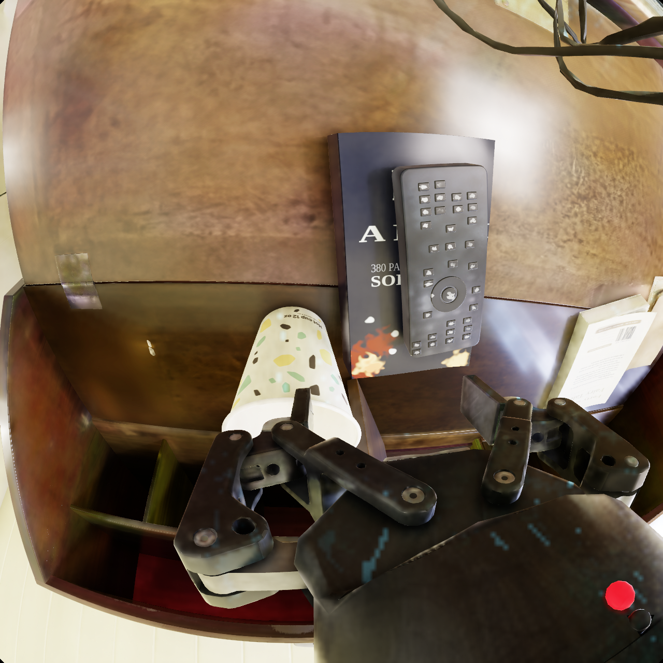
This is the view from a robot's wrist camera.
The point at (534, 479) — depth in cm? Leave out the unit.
7.4
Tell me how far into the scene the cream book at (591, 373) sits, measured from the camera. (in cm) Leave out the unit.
33.7
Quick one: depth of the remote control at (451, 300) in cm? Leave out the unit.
21.0
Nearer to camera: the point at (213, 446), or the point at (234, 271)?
point at (213, 446)
